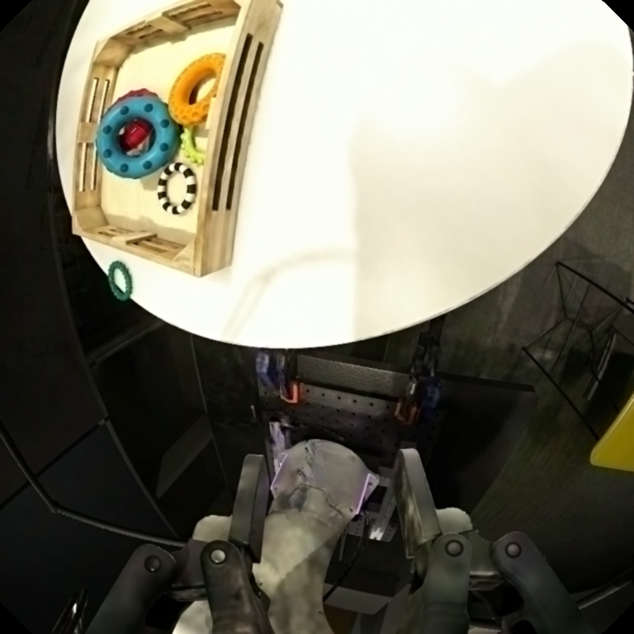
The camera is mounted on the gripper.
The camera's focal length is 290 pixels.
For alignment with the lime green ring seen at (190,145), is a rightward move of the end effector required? No.
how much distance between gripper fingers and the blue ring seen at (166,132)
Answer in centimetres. 33.5cm.
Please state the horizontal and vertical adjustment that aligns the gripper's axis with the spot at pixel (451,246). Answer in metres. Right: 0.107m, then up: 0.056m.
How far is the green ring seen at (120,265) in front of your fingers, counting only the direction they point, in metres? 0.292m.
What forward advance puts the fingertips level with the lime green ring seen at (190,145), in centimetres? 23.9cm.
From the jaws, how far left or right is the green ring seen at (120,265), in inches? Left: 11.8in.
